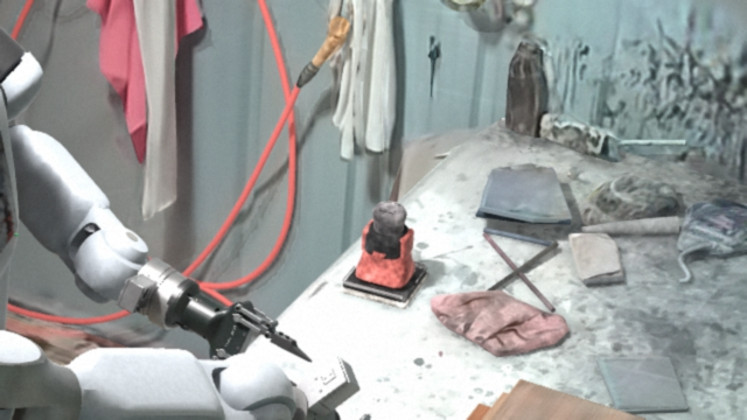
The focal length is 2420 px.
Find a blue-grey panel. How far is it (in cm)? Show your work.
Position in the image: (515, 196)
Opposite edges: (483, 191), (563, 195)
Apparent span = √((563 − 483)² + (195 − 191)²) = 80 px
True span ≈ 13.0 cm
Distance from the camera = focal length × true span / apparent span = 2420 × 13.0 / 80 = 393.2 cm
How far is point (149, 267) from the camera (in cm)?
316.0
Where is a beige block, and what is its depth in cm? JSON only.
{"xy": [586, 249], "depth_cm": 373.4}
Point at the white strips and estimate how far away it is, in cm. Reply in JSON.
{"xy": [377, 28], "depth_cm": 405.6}
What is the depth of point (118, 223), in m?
3.209
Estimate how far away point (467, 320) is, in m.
3.525
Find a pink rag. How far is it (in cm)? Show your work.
Position in the image: (474, 310)
Opposite edges: (434, 296), (552, 345)
Apparent span = √((552 − 434)² + (345 − 296)²) = 128 px
True span ≈ 19.8 cm
Distance from the camera = focal length × true span / apparent span = 2420 × 19.8 / 128 = 374.3 cm
